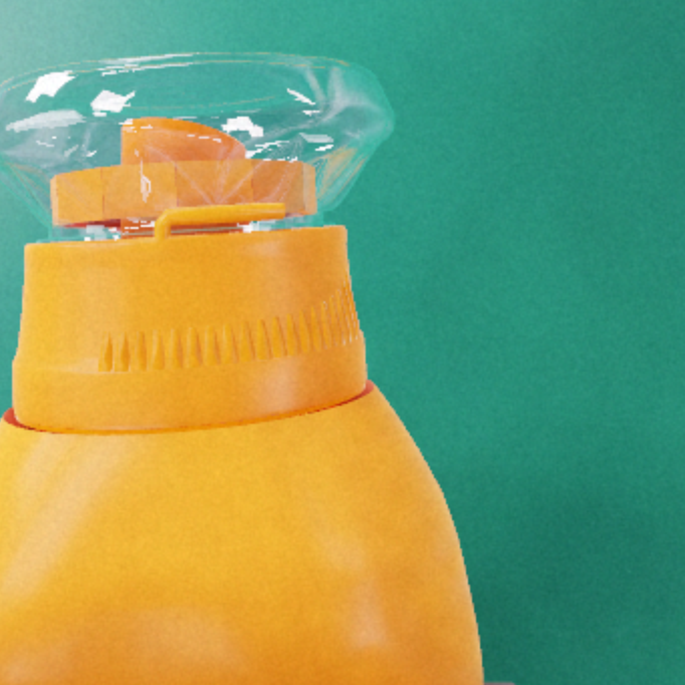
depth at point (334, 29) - 10.2in
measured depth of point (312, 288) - 5.3in
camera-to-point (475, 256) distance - 10.0in
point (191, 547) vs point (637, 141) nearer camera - point (191, 547)
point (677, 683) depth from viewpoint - 9.5in
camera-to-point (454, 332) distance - 9.8in
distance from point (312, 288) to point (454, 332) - 4.8in
